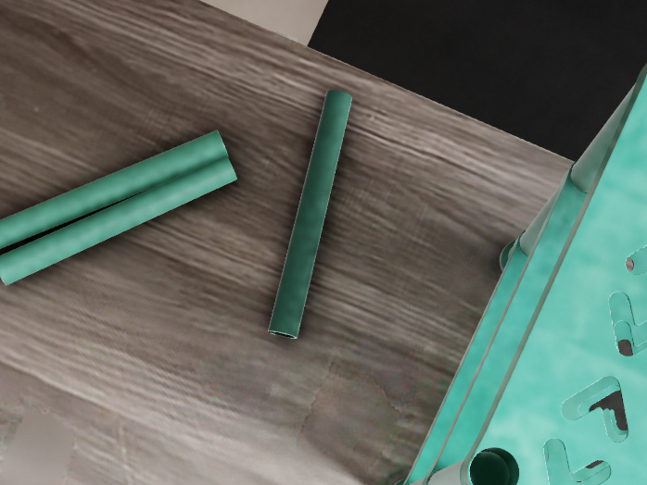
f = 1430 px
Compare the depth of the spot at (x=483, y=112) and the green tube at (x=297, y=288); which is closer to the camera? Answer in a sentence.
Looking at the spot at (x=483, y=112) and the green tube at (x=297, y=288), the camera sits closer to the green tube at (x=297, y=288).

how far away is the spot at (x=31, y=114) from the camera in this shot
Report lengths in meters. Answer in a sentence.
The spot at (x=31, y=114) lies at roughly 1.045 m from the camera.

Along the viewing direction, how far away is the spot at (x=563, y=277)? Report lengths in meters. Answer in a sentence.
Measured from the camera, the spot at (x=563, y=277) is 0.582 m away.

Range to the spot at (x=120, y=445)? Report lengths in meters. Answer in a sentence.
The spot at (x=120, y=445) has a depth from the camera of 1.001 m.

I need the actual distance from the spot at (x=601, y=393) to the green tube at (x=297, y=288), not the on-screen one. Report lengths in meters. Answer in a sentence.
The 3D distance between the spot at (x=601, y=393) and the green tube at (x=297, y=288) comes to 0.220 m.

